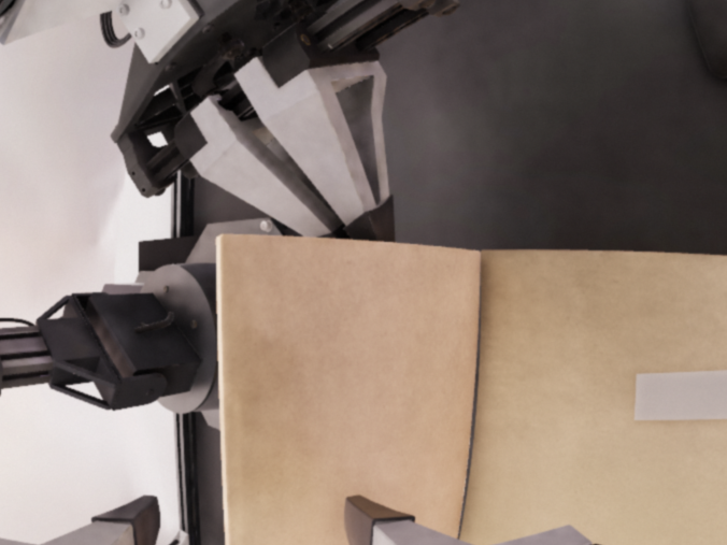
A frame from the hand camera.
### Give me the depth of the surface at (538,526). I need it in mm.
191 mm.

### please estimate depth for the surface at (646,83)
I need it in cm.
27.1 cm.

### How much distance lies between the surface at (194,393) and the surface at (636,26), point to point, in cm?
42.4 cm.

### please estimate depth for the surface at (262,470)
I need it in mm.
139 mm.

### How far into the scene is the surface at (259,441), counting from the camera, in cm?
13.9 cm.

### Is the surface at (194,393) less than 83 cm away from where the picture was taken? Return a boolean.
True

